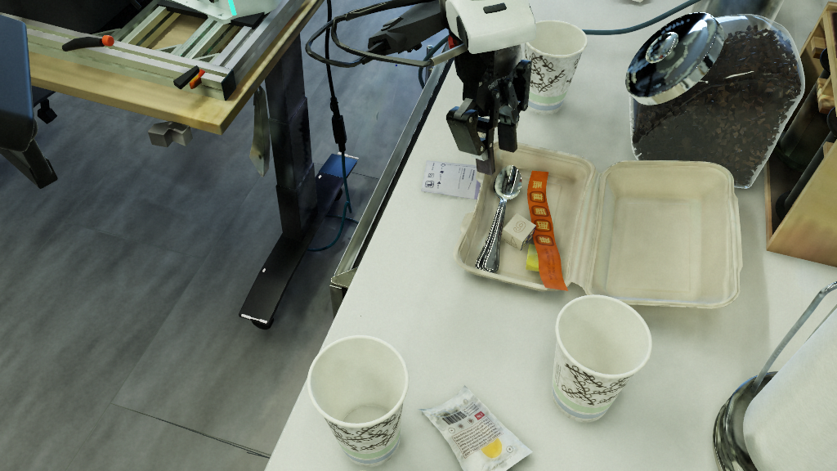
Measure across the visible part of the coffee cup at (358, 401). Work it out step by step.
True size ~ 8.2 cm
Opposite edges: (327, 423), (407, 370)
Apparent size = sqrt((407 - 327)**2 + (423 - 370)**2) = 96 px
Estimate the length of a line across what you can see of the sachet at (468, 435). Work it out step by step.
True size ~ 5.7 cm
Opposite edges: (451, 448), (494, 416)
Apparent size = sqrt((494 - 451)**2 + (448 - 416)**2) = 54 px
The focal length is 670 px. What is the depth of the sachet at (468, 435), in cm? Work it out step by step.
Depth = focal length * true size / apparent size = 670 * 5.7 / 54 = 70.7 cm
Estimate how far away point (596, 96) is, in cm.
103.4
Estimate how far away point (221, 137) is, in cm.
223.1
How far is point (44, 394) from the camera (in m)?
1.624
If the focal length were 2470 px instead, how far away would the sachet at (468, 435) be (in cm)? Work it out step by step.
Depth = focal length * true size / apparent size = 2470 * 5.7 / 54 = 260.7 cm
